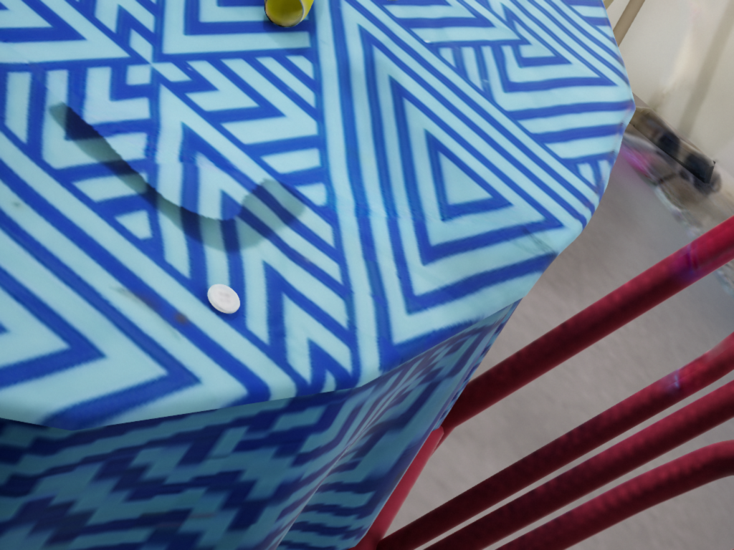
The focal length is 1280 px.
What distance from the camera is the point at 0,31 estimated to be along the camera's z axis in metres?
0.462

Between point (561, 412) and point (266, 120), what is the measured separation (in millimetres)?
1434

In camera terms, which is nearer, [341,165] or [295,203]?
[295,203]

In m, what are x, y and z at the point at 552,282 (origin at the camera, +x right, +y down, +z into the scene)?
(0.307, 0.012, 2.115)

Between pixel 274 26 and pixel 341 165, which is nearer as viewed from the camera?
pixel 341 165

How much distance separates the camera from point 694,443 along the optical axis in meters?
2.037

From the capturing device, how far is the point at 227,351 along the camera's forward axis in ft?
1.378

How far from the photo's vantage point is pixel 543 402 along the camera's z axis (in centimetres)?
188.2

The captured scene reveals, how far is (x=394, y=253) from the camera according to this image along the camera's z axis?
1.671 ft

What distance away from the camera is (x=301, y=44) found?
57.5 centimetres

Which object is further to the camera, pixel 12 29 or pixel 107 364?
pixel 12 29

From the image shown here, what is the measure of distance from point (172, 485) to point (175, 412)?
5.9 cm

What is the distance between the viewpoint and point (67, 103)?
45.7 cm

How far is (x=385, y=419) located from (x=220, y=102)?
165 millimetres

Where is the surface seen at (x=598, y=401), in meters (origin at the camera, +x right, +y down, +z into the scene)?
(0.355, 0.195, 1.963)

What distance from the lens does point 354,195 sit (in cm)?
52.0

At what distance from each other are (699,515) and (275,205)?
157.3 centimetres
